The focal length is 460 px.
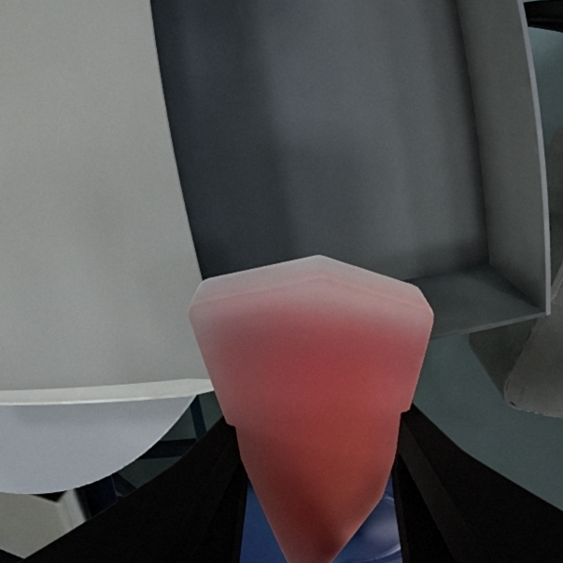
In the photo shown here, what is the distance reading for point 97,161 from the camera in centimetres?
13.5

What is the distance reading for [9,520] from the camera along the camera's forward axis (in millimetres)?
547

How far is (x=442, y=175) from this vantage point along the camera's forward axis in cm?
18.7

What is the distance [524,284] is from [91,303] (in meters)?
0.158

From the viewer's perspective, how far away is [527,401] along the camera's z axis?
673 millimetres

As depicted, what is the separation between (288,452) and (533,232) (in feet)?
0.362

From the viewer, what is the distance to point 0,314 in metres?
0.156

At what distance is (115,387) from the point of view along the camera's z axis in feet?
0.526

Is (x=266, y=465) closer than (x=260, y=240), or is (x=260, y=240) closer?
(x=266, y=465)

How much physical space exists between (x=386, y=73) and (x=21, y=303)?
0.170m

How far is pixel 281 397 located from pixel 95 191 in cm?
8.9

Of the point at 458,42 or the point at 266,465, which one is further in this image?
the point at 458,42

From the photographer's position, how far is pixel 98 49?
0.123 m

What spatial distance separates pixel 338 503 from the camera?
4.22 inches

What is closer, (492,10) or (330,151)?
(492,10)

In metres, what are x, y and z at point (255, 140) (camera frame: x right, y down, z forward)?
(-0.012, -0.059, 0.188)

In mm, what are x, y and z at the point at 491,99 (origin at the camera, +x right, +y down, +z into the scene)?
(80, -69, 155)
